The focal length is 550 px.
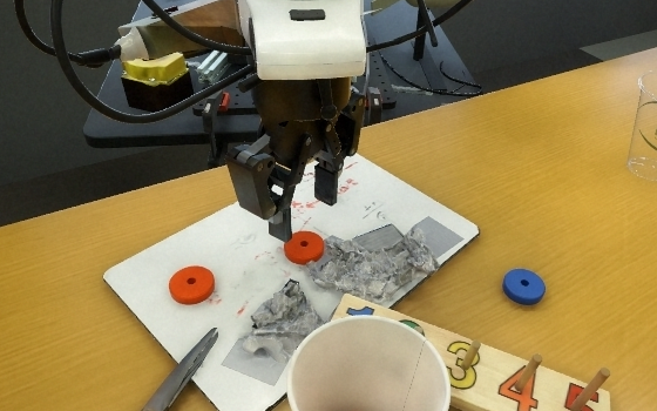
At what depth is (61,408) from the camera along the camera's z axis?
409 mm

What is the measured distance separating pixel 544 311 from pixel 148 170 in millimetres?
2056

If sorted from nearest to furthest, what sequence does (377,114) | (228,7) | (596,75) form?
(228,7), (377,114), (596,75)

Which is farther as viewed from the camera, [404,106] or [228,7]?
[404,106]

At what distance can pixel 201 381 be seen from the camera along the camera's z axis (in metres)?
0.417

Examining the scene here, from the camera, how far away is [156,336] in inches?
17.58

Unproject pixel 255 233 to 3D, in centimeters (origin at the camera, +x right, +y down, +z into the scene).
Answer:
(-7.0, 2.6, 53.7)

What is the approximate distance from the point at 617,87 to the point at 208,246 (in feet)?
2.186

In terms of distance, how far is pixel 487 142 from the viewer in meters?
0.685

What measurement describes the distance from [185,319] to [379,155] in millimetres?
308

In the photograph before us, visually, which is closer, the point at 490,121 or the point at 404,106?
the point at 490,121

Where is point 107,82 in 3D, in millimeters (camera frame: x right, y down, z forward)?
(-349, -195, 888)

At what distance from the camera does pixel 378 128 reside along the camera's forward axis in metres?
0.706

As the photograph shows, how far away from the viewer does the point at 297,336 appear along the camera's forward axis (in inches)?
16.99

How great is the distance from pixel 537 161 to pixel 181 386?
0.475 meters

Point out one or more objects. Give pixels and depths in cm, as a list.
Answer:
- orange disc (303, 250): 50.7 cm
- large grey crumpled tape (352, 274): 48.6 cm
- small grey crumpled tape (275, 328): 43.4 cm
- blue disc (530, 292): 47.9 cm

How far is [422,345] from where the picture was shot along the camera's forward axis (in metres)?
0.323

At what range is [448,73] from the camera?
93.0 cm
